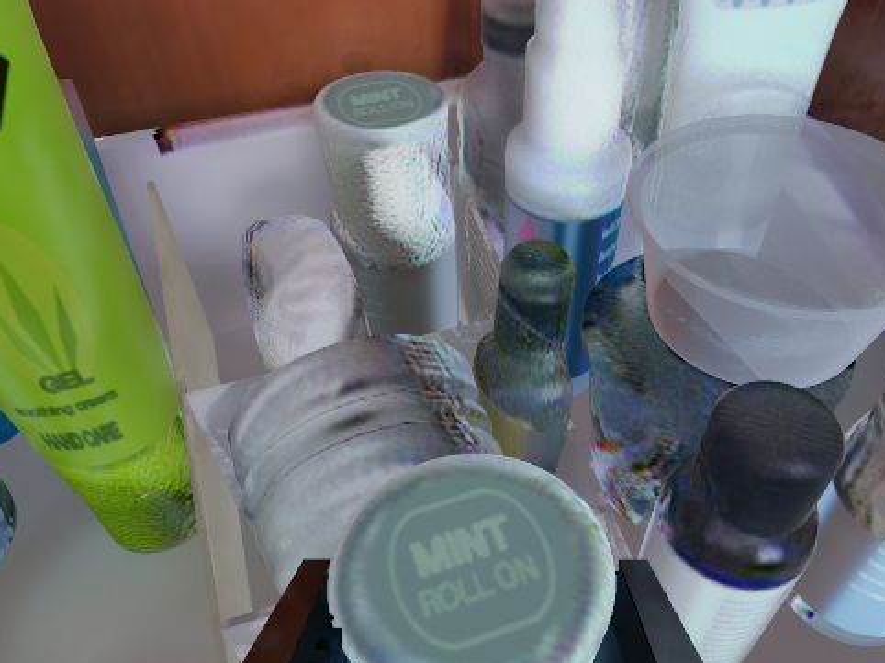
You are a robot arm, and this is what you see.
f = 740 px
Operator: Identify whether the small bottle at [527, 397] is left or right of the gripper in the image.
Robot: Right.
Operator: Figure out whether the black capped white bottle at [724, 518] lies left or right of the hand.
Robot: Right.
Operator: In the wrist camera image, does the gripper need to move up or down to point straight at the small bottle at [527, 397]?
Robot: Up.
Operator: How far should I advance the hand so its fingertips are level with the small bottle at [527, 397]? Give it in centimetres.
Robot: Around 6.4cm.
Operator: What's the camera depth reading for the black capped white bottle at [724, 518]? Give it in centimetres.
Robot: Around 11.9cm.
